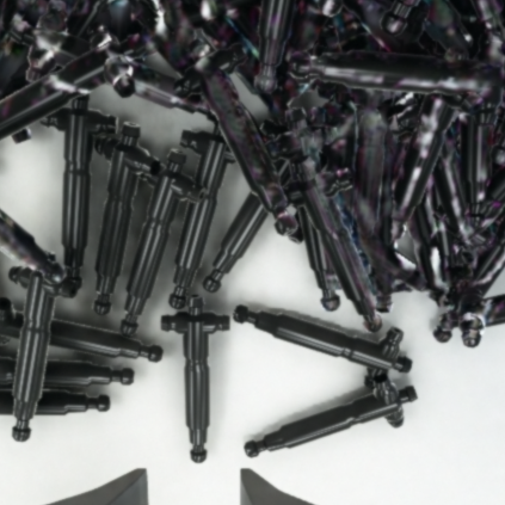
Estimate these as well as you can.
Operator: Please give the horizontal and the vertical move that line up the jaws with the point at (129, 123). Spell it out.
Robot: nineteen millimetres to the left; eighty-seven millimetres up
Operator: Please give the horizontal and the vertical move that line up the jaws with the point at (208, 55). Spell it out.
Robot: three millimetres to the right; one hundred four millimetres up
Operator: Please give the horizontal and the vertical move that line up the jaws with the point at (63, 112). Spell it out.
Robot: thirty-seven millimetres to the left; eighty-nine millimetres up
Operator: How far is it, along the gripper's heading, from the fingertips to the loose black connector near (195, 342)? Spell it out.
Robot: forty-seven millimetres
